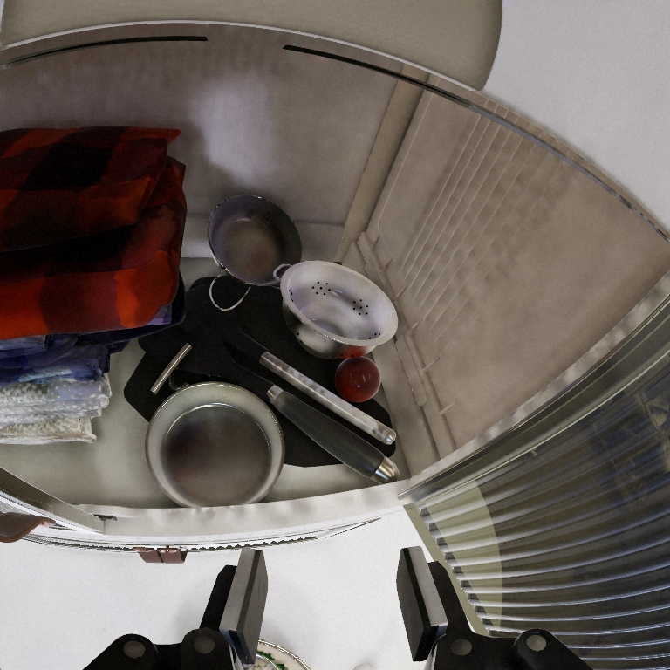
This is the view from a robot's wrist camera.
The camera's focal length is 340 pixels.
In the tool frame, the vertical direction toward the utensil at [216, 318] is up.
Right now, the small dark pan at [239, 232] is 0.27 m from the gripper tips.
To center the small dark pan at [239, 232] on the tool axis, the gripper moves 0.09 m left and 0.14 m up.
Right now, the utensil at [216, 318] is 0.23 m from the gripper tips.
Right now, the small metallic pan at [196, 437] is 0.16 m from the gripper tips.
